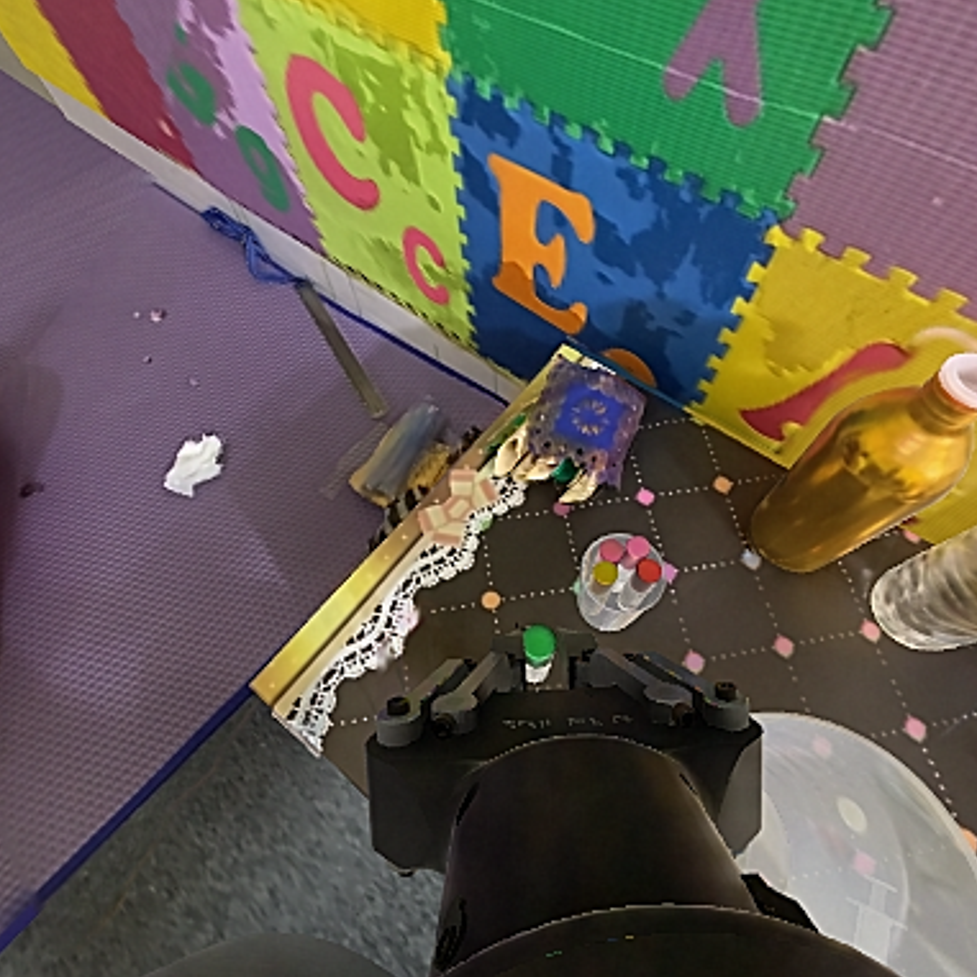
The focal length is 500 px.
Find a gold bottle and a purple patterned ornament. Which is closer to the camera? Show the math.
Gold bottle: pixel (834, 496), depth ≈ 31.1 cm
Purple patterned ornament: pixel (585, 406), depth ≈ 43.5 cm
Compare the depths: 31.1 < 43.5
Closer: gold bottle
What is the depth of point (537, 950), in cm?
4.0
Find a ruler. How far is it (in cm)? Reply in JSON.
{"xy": [357, 383], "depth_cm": 80.1}
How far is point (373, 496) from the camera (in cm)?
68.8
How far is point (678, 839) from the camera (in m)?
0.066
